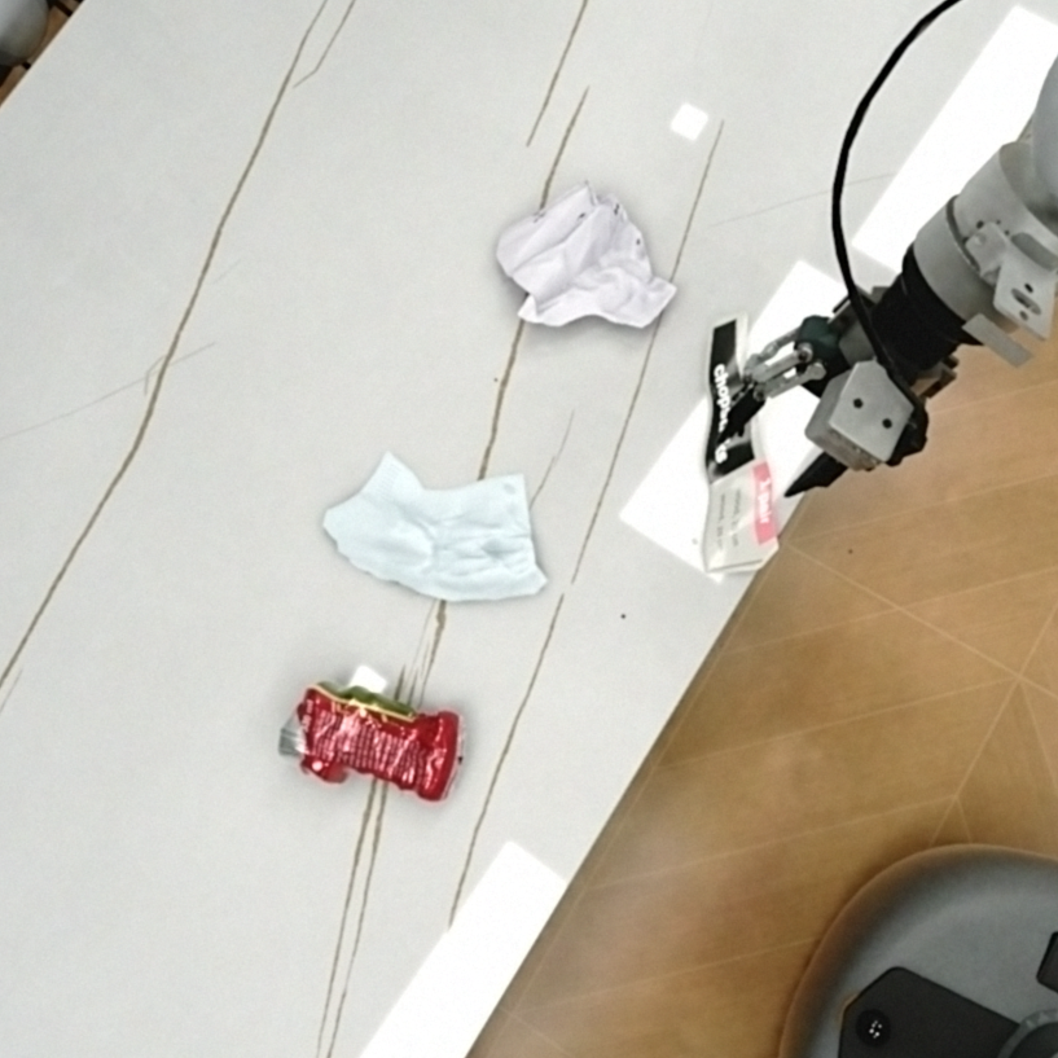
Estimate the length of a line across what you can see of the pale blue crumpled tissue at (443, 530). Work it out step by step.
Actual span ≈ 16.1 cm
Edge pixels: (327, 511), (533, 545)
Apparent span = sqrt((533 - 327)^2 + (545 - 511)^2) = 209 px
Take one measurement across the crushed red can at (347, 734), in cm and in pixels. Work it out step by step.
Actual span ≈ 12.6 cm
Edge pixels: (284, 723), (464, 755)
Apparent span = sqrt((464 - 284)^2 + (755 - 723)^2) = 183 px
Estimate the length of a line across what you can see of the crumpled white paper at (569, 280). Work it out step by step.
Actual span ≈ 11.9 cm
Edge pixels: (518, 314), (642, 234)
Apparent span = sqrt((642 - 518)^2 + (314 - 234)^2) = 148 px
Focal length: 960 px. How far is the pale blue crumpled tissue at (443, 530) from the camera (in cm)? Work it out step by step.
Distance from the camera = focal length * actual span / apparent span = 960 * 16.1 / 209 = 74.0 cm
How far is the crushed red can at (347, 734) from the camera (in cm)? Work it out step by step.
Distance from the camera = focal length * actual span / apparent span = 960 * 12.6 / 183 = 66.1 cm
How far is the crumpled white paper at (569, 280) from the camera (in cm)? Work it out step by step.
Distance from the camera = focal length * actual span / apparent span = 960 * 11.9 / 148 = 77.2 cm
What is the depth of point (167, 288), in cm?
79.8
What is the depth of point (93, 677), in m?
0.735
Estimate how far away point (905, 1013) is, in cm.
107.6
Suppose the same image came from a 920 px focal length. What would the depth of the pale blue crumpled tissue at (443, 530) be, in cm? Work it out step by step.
Distance from the camera = focal length * actual span / apparent span = 920 * 16.1 / 209 = 70.9 cm
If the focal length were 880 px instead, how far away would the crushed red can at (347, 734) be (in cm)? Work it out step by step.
Distance from the camera = focal length * actual span / apparent span = 880 * 12.6 / 183 = 60.6 cm
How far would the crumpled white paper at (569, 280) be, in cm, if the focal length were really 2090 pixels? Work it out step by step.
Distance from the camera = focal length * actual span / apparent span = 2090 * 11.9 / 148 = 168.0 cm
